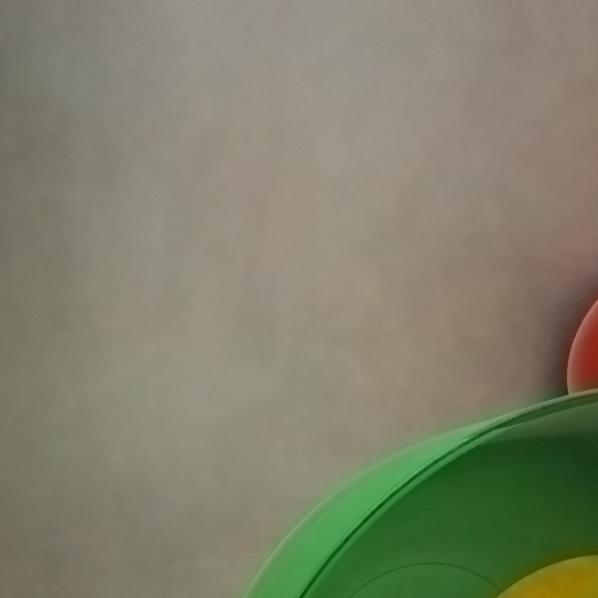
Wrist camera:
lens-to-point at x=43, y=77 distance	0.273 metres
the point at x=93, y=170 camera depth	0.274 metres
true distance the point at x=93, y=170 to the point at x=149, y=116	0.024 metres
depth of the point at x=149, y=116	0.280 metres
